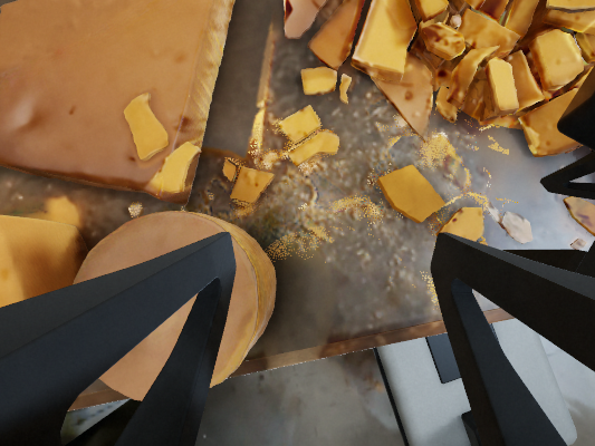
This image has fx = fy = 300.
Input: What is the depth value of the large brown slab seen at (73, 57)? Tell me briefly.
Output: Maybe 0.277m.
Input: Report the depth value at the spot at (10, 193). Tell me briefly.
Output: 0.315m.
Input: If you measured from the camera, how much farther would the spot at (8, 131) be than the spot at (86, 277)? Answer in a sentence.
Output: The spot at (8, 131) sits 0.058m further back.
Input: Can you tell how far the flat orange-brown wedge seen at (343, 22) is from the camera? Tell me briefly.
Output: Estimated at 0.310m.
Input: How far is the spot at (526, 160) from me, looking through this camera? Tell me briefly.
Output: Somewhere near 0.285m.
Input: how far apart the spot at (537, 181) and the spot at (8, 131)
Tell me briefly.
Output: Just about 0.487m.
Input: camera to the spot at (550, 112) distance pls
Tell me briefly.
Output: 0.262m, roughly.
Input: Where along the depth axis is the spot at (345, 35), counting from the camera? Tell me briefly.
Output: Somewhere near 0.309m.
